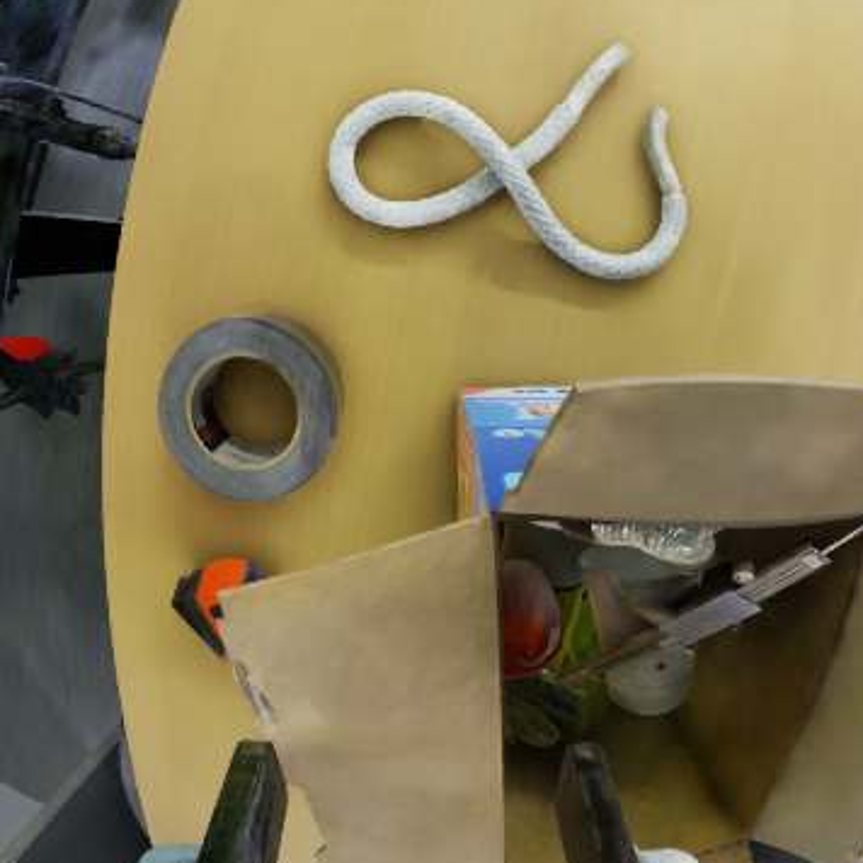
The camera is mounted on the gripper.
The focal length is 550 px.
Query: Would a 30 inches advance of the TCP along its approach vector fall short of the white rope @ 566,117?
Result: nope
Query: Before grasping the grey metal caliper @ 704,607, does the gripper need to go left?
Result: nope
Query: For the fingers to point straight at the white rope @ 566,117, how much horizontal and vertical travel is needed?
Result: 3.7 inches to the right and 7.8 inches up, roughly.
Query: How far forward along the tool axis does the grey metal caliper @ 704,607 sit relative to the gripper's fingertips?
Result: Approx. 4.9 inches.
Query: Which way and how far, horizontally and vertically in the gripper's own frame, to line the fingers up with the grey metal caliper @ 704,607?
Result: To center the grey metal caliper @ 704,607 on the tool axis, the gripper moves 5.5 inches to the right and 2.4 inches down.
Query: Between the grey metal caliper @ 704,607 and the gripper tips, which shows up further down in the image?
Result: The gripper tips are further down in the image.
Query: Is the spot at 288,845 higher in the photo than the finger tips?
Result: Nope.
